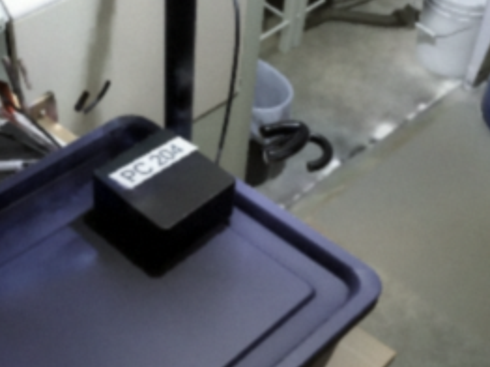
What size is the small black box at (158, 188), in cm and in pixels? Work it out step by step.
Physical size ≈ 13.0 cm
Endpoints: (117, 155), (210, 230)
Size in the image = √((210 - 117)² + (230 - 155)²) = 119 px
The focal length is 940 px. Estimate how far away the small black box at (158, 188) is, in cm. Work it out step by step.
Depth = focal length × physical size / size in the image = 940 × 13.0 / 119 = 102.7 cm
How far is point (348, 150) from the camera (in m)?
2.555
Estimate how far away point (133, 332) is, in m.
0.934
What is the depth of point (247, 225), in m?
1.055
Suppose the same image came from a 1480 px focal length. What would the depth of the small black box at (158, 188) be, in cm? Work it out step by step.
Depth = focal length × physical size / size in the image = 1480 × 13.0 / 119 = 161.7 cm
